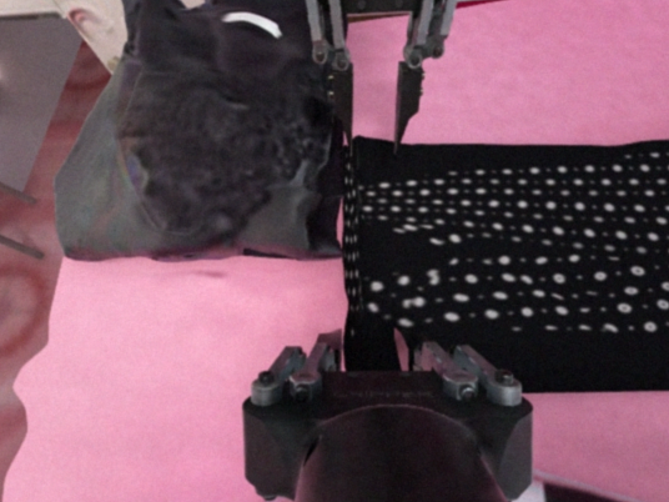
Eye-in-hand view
how far is it the folded dark garment near (271, 217) to the spot at pixel (345, 95)
A: 10.5 cm
B: 14.8 cm
C: 7.4 cm
D: 5.2 cm
=> A
how far between the spot at pixel (315, 490) and the spot at pixel (225, 61)
A: 55.6 cm
B: 34.6 cm
=> B
Seen from the camera, which is farther off, the spot at pixel (225, 61) or the folded dark garment near (271, 217)?
A: the spot at pixel (225, 61)
B: the folded dark garment near (271, 217)
=> A
Which is the more faraway one, the spot at pixel (177, 106) or the spot at pixel (345, 95)?
A: the spot at pixel (345, 95)
B: the spot at pixel (177, 106)
=> B
Which of the two, the spot at pixel (315, 490) or the spot at pixel (418, 210), is further from the camera?
A: the spot at pixel (418, 210)
B: the spot at pixel (315, 490)
=> A
depth from camera for the spot at pixel (411, 437)
A: 7.4 cm
B: 4.6 cm
C: 2.9 cm
=> A
Could you tell me how far apart the spot at pixel (411, 437) and the spot at pixel (395, 232) really are?
A: 50.5 cm
B: 34.2 cm
C: 15.6 cm
D: 23.1 cm
=> D
